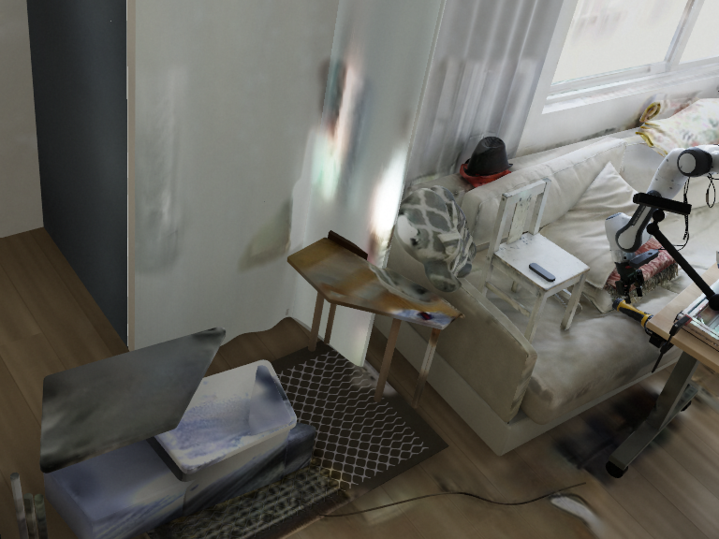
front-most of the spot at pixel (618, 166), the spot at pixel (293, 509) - the spot at pixel (293, 509)
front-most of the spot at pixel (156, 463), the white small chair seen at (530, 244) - the spot at pixel (156, 463)
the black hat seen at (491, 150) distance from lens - 3.71 m
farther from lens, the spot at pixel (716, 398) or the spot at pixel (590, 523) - the spot at pixel (716, 398)
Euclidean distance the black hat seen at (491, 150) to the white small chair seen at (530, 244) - 0.42 m
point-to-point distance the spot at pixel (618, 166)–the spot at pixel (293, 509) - 2.06 m
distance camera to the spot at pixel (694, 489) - 3.67 m
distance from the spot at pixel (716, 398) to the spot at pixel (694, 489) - 0.58 m
